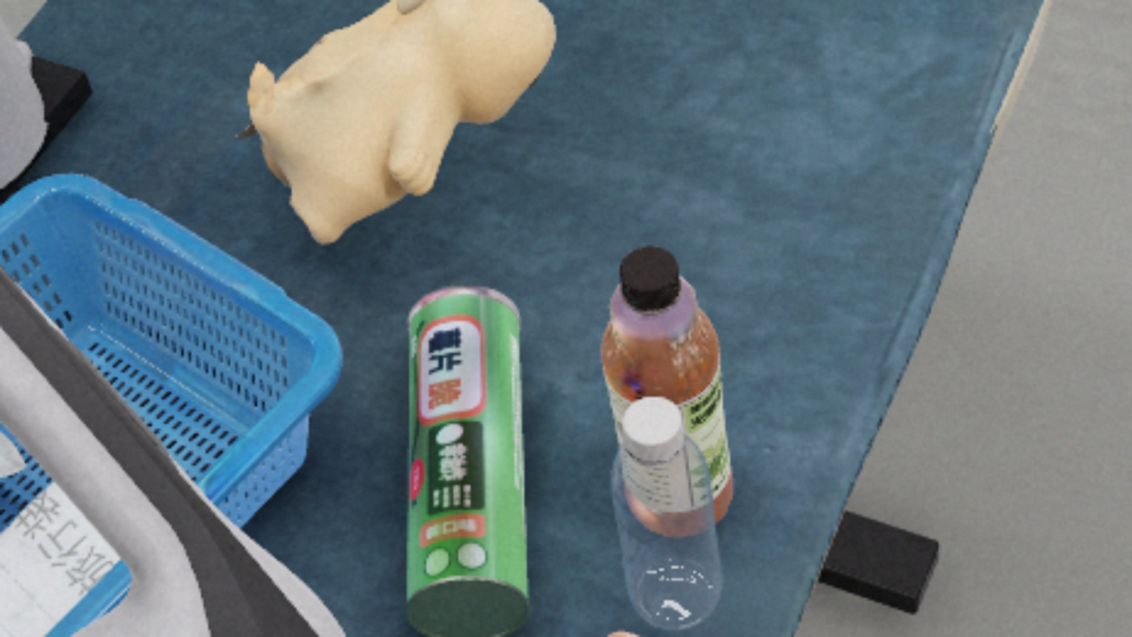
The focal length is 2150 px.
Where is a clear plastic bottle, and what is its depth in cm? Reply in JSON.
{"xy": [660, 550], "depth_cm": 113.3}
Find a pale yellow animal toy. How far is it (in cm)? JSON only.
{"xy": [336, 106], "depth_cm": 130.6}
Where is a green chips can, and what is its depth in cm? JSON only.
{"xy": [464, 545], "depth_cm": 117.9}
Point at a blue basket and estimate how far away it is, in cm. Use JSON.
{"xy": [40, 211], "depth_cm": 134.2}
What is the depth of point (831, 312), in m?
1.345
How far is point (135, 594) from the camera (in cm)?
77.4
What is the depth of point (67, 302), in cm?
137.6
